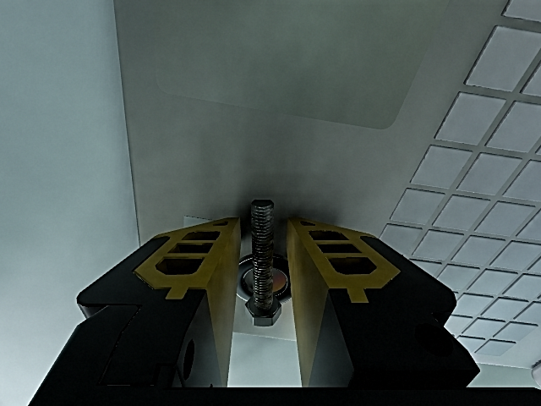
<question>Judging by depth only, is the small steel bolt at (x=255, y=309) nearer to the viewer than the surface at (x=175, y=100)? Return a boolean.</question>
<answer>False</answer>
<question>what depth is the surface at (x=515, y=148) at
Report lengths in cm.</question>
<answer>9.6 cm</answer>
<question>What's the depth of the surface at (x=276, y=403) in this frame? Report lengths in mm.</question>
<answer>34 mm</answer>
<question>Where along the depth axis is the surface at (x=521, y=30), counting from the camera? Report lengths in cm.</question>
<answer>7.8 cm</answer>
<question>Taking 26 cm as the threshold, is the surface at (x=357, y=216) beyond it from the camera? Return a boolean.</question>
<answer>False</answer>
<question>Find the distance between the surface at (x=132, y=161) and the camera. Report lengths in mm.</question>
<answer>102 mm</answer>
